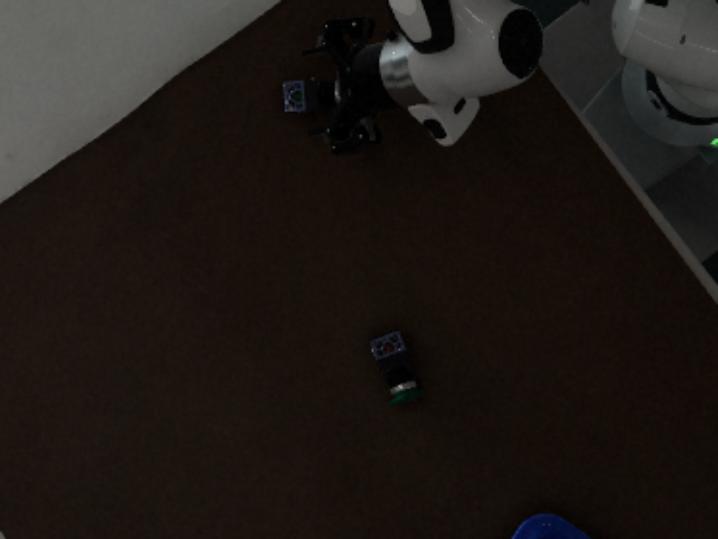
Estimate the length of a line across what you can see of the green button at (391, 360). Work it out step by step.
Real size ≈ 8.0 cm
Endpoints: (381, 334), (408, 402)
Apparent size = sqrt((408 - 381)^2 + (402 - 334)^2) = 73 px
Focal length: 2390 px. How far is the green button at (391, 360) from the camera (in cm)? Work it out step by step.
Depth = focal length * real size / apparent size = 2390 * 8.0 / 73 = 261.9 cm
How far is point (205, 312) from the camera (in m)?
2.690
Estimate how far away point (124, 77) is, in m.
2.730
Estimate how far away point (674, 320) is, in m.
2.661
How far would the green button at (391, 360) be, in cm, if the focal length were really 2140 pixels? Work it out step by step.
Depth = focal length * real size / apparent size = 2140 * 8.0 / 73 = 234.5 cm
